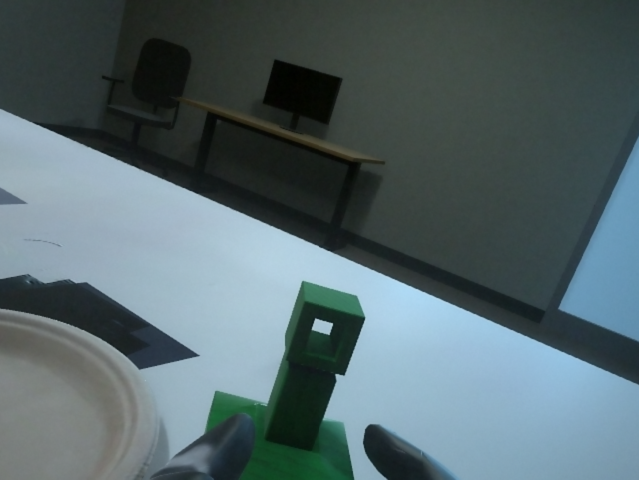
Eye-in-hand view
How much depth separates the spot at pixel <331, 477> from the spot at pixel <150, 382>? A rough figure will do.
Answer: Looks like 0.19 m.
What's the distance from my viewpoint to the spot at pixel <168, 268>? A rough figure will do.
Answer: The spot at pixel <168, 268> sits about 0.57 m away.
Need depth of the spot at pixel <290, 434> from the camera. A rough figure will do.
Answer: The camera is 0.17 m from the spot at pixel <290, 434>.
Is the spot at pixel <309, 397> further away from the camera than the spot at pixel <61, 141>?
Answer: no
